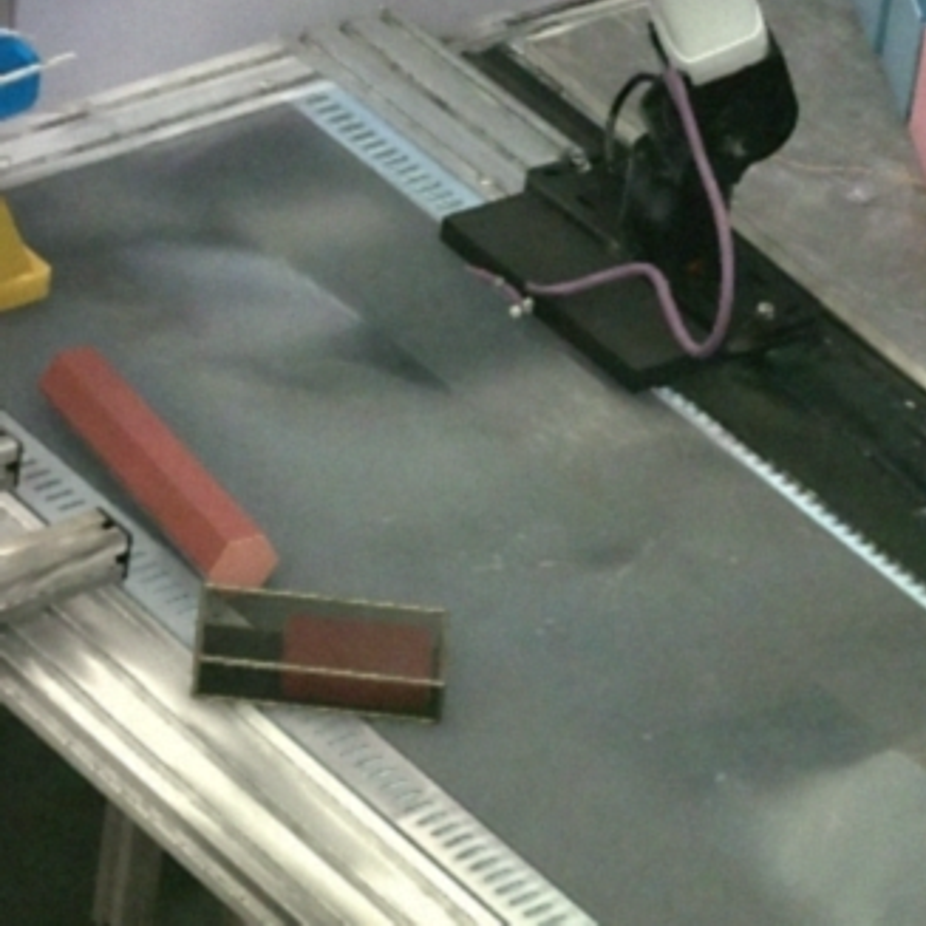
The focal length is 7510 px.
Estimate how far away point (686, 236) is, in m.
4.32
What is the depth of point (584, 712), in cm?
399.4
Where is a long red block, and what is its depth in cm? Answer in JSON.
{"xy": [145, 440], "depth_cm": 407.2}
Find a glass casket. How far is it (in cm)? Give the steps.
Location: (259, 641)
Endpoints: (195, 640), (446, 667)
Apparent size = √((446 - 195)² + (667 - 640)²) = 252 px
Physical size ≈ 13.2 cm
Depth = focal length · physical size / apparent size = 7510 · 13.2 / 252 = 393.4 cm
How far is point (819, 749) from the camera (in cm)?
400.2
